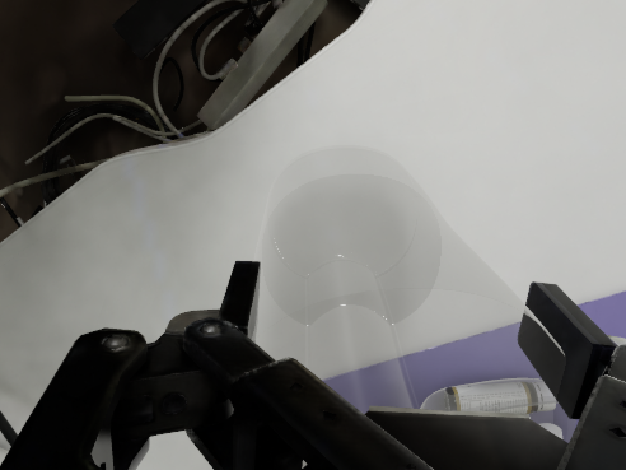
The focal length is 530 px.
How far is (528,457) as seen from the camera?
0.089m

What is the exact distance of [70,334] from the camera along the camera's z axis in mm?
406

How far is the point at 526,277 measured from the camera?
0.391 meters

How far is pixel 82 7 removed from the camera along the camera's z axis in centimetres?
102.0

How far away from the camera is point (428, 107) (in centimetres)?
35.2

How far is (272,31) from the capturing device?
37.70 inches

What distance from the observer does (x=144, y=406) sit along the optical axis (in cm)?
11.1

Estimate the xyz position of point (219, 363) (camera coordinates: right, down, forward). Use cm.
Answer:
(-1.8, 2.5, 10.3)

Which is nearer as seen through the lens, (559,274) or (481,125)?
(481,125)

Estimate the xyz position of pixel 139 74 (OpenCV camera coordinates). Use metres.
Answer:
(-0.340, -0.314, 1.059)

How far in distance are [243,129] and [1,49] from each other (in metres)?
0.928

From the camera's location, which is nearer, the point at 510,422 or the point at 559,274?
the point at 510,422

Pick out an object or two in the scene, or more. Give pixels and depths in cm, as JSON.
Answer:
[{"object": "clear container", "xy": [308, 228], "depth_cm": 18.7}]

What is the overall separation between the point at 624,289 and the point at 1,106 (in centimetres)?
113.2

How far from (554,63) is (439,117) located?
7.8cm

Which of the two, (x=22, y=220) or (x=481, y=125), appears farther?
(x=22, y=220)

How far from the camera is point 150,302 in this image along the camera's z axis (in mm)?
398

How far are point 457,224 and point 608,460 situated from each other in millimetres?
305
